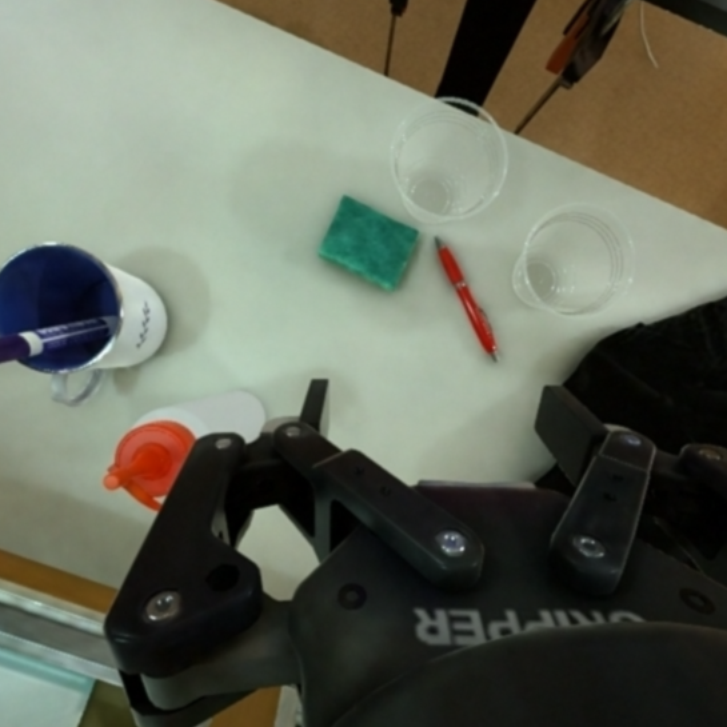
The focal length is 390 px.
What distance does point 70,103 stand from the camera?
14.85 inches

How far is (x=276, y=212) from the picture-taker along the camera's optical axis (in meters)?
0.385

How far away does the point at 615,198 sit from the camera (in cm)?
40.0

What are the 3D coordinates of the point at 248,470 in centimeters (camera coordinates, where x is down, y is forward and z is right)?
(2.9, 10.5, -3.1)

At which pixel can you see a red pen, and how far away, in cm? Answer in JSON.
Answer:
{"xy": [488, 338], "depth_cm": 38.1}

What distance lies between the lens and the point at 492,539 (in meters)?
0.080

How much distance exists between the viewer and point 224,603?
0.207 ft

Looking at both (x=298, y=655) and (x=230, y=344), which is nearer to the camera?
(x=298, y=655)

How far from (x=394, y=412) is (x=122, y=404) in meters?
0.266

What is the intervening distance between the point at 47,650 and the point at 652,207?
63.3 cm

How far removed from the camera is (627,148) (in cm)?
120.4

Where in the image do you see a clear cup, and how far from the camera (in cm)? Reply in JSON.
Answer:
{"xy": [587, 266], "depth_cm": 36.6}

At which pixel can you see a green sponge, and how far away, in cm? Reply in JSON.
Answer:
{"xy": [375, 244], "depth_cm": 36.9}

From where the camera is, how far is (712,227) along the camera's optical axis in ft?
1.328

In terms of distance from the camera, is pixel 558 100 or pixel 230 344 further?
pixel 558 100

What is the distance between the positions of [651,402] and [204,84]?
0.516 meters

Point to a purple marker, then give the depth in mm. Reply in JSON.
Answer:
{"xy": [90, 327], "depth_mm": 335}

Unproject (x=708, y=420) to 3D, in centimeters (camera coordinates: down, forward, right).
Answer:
(5.5, 35.9, 32.4)

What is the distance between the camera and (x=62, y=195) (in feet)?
1.236

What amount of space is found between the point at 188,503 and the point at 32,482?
0.414 metres
